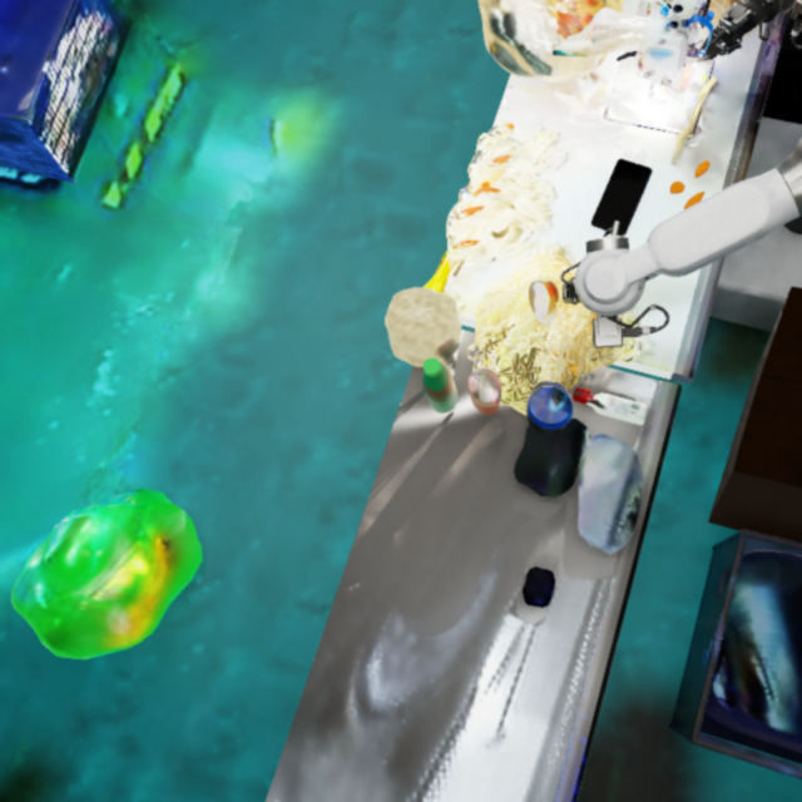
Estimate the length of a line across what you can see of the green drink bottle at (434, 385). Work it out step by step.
True size ≈ 5.5 cm
Edge pixels: (423, 389), (453, 380)
Size in the image = √((453 - 423)² + (389 - 380)²) = 31 px
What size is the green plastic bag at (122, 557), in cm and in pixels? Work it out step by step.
True size ≈ 46.3 cm
Edge pixels: (46, 646), (171, 501)
Size in the image = √((171 - 46)² + (646 - 501)²) = 191 px
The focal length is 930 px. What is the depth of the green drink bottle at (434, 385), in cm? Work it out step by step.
Depth = focal length · true size / size in the image = 930 · 5.5 / 31 = 165.0 cm
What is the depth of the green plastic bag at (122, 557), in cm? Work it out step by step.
Depth = focal length · true size / size in the image = 930 · 46.3 / 191 = 225.4 cm
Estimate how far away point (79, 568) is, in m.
2.28
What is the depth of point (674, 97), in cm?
188.3
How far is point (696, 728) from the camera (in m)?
1.88
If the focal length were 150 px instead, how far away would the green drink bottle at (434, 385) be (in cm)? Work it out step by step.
Depth = focal length · true size / size in the image = 150 · 5.5 / 31 = 26.6 cm
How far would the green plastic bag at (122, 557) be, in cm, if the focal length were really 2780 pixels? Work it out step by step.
Depth = focal length · true size / size in the image = 2780 · 46.3 / 191 = 673.9 cm
